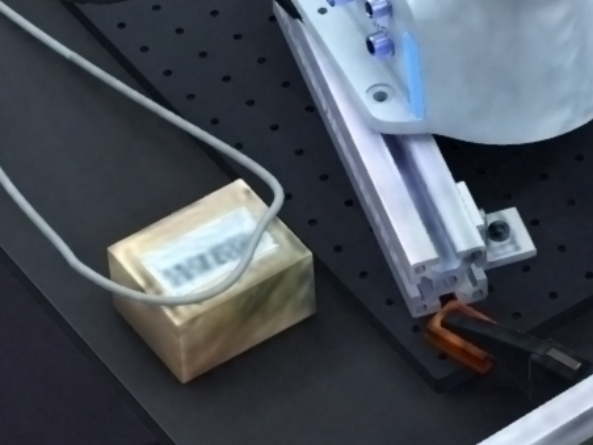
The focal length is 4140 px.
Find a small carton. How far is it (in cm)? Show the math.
Position in the image: (202, 344)
Edges: (144, 340), (312, 259)
Size in pixels = √((312 − 144)² + (340 − 259)²) = 187 px
True size ≈ 10.6 cm
Depth = focal length × true size ÷ size in pixels = 4140 × 10.6 ÷ 187 = 234.7 cm
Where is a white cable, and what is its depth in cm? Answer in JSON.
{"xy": [8, 185], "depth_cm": 237.0}
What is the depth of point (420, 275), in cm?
230.0
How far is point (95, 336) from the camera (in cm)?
235.6
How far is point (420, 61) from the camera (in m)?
2.323
